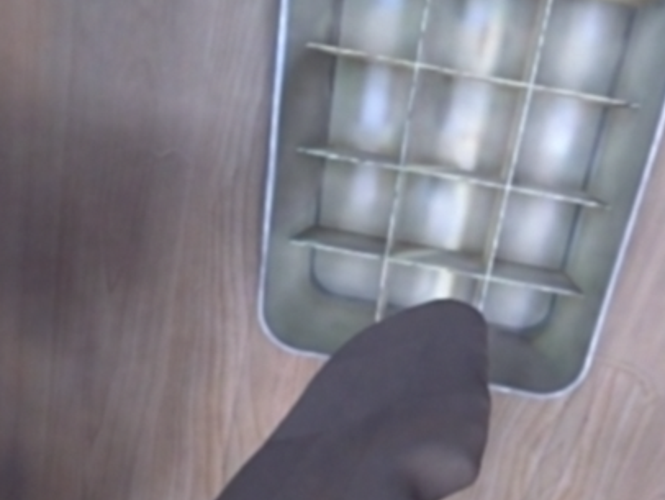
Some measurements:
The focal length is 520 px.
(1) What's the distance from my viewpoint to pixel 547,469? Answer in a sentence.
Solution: It's 38.9 cm away.
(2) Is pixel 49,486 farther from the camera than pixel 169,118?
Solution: yes
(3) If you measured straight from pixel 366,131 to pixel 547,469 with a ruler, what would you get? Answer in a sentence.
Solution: My estimate is 30.0 cm.
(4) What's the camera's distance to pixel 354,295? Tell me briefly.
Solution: Approximately 38.0 cm.
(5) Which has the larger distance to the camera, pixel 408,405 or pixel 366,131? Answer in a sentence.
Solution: Pixel 366,131, it's more distant.
